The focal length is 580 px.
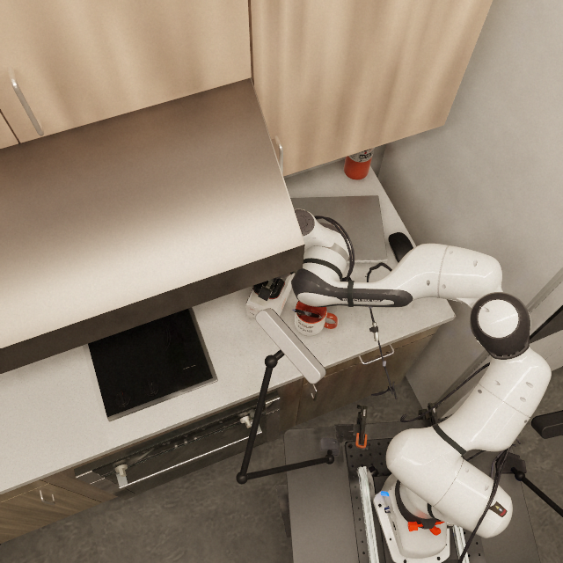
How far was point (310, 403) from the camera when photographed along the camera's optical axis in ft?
6.570

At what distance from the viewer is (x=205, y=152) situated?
3.104ft

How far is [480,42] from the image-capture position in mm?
1245

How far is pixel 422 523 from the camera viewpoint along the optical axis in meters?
1.284

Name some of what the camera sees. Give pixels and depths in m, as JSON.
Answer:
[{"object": "oven door", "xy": [127, 488], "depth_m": 1.949}]

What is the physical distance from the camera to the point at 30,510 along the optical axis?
1.800 metres

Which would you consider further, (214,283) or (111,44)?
(214,283)

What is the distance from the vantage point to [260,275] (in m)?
1.029

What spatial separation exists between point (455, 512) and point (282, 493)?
1.182m

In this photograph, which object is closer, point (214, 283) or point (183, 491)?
point (214, 283)

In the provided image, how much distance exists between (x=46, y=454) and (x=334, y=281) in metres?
0.863

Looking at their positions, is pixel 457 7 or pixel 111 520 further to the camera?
pixel 111 520

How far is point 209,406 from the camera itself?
1520mm

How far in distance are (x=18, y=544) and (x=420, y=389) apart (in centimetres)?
163.9

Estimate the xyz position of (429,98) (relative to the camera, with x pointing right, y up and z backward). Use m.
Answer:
(0.304, 0.376, -1.191)

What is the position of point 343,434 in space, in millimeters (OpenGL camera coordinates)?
(165, -405, -1541)

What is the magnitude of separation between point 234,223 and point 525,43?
677 mm

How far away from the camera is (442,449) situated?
1089mm
